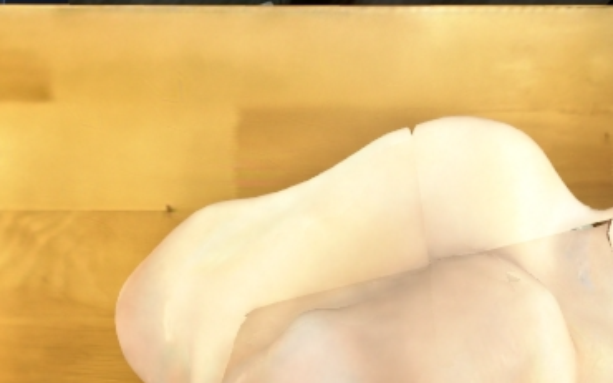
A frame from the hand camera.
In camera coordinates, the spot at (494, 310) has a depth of 16cm.
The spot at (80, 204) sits 39cm from the camera.
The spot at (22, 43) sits 40cm from the camera.
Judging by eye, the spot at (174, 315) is 24cm from the camera.
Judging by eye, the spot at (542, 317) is 16cm from the camera.
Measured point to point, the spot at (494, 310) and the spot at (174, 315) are 14cm apart.
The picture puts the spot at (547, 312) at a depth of 16cm.
